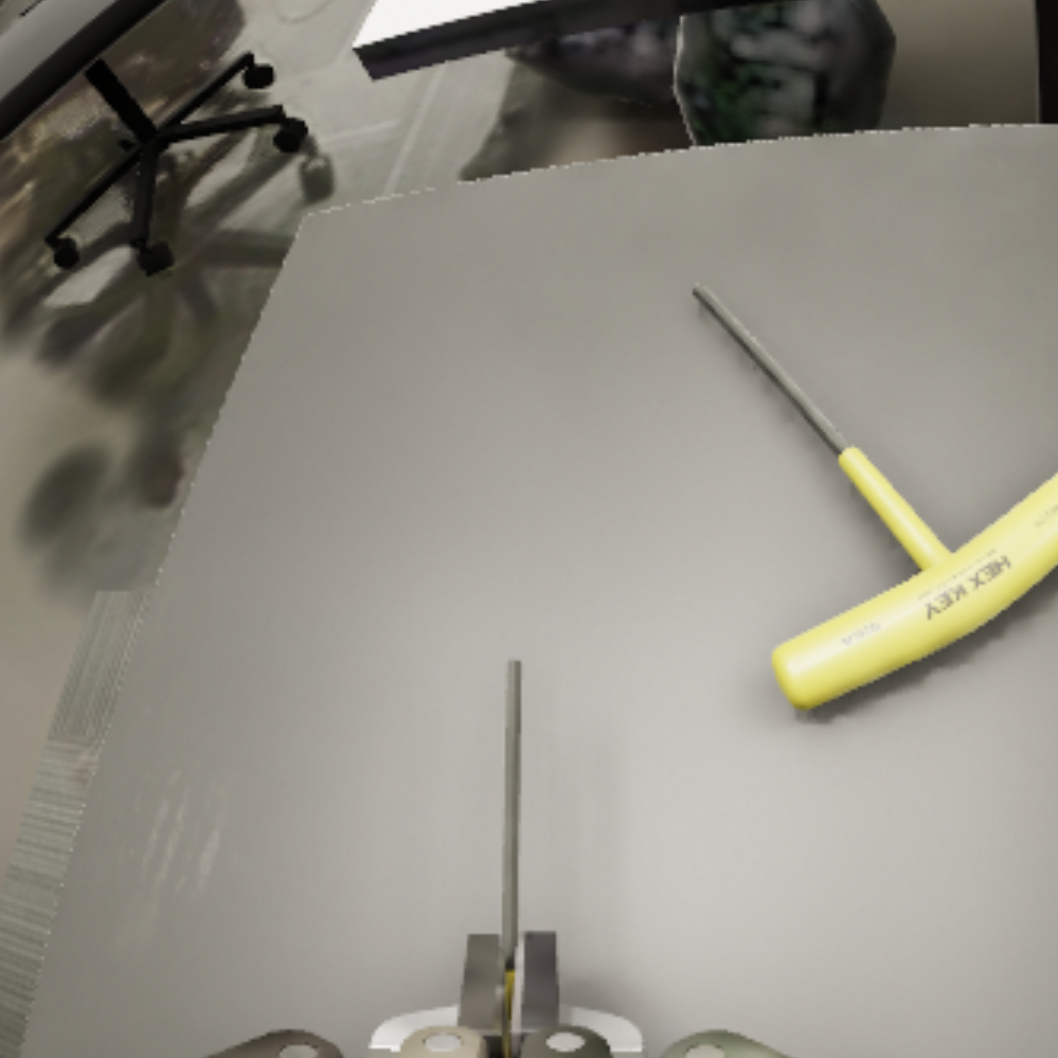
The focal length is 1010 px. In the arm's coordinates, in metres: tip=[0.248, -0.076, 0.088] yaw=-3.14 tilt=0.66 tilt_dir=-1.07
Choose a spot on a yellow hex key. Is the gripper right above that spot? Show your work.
Yellow hex key: pixel (1008, 570)
Where the gripper would land: (545, 993)
Gap right in the image: about 0.098 m
Gap up in the image: about 0.068 m
Image right, in the arm's axes = (cos(yaw), sin(yaw)) = (cos(-3.14), sin(-3.14)) = (-1.000, -0.002)
Image up, in the arm's axes = (-sin(yaw), cos(yaw)) = (0.002, -1.000)
Move = gap right * image right + gap up * image up = 0.098 * (-1.000, -0.002) + 0.068 * (0.002, -1.000) = (-0.098, -0.068) m
Target = tip + move = (0.248, -0.076) + (-0.098, -0.068) = (0.150, -0.144) m
Length of the move = sqrt((-0.098)^2 + (-0.068)^2) = 0.119 m
Lined up (within 0.02 m)? 0.119 >= 0.02, so no
